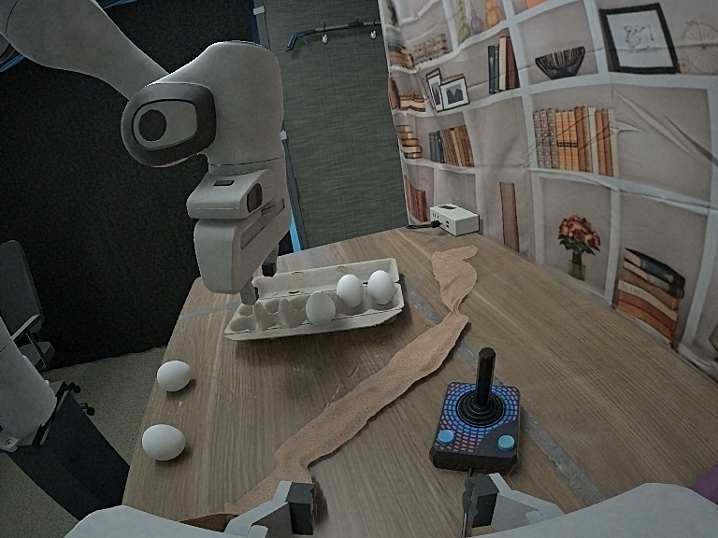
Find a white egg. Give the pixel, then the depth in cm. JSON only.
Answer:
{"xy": [316, 304], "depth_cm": 48.1}

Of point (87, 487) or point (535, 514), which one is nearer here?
point (535, 514)

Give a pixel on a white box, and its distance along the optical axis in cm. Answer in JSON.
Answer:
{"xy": [460, 226], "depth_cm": 79.2}

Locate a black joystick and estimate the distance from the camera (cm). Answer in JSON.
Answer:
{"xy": [471, 425], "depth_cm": 28.5}

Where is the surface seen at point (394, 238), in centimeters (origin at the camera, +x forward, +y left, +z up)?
(85.1, -9.0, 7.8)

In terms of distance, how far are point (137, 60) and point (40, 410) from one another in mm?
564

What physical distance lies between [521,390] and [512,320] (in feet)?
0.478

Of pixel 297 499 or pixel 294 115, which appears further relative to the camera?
pixel 294 115

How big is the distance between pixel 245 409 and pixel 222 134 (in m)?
0.327

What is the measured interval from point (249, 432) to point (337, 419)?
4.26 inches

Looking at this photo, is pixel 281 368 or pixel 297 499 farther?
pixel 281 368

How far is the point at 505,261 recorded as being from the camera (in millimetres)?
647

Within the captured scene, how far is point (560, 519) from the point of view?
0.069 metres

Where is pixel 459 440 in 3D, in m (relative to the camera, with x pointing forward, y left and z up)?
(0.272, -0.093, -0.159)

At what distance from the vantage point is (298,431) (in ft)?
1.127

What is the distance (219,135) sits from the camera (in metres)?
0.295

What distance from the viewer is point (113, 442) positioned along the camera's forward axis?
49.77 inches

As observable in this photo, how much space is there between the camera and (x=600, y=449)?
0.797 ft

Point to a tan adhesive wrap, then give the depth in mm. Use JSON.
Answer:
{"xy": [330, 422], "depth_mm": 353}

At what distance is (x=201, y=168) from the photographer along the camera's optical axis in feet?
5.534

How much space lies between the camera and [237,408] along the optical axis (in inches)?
15.35
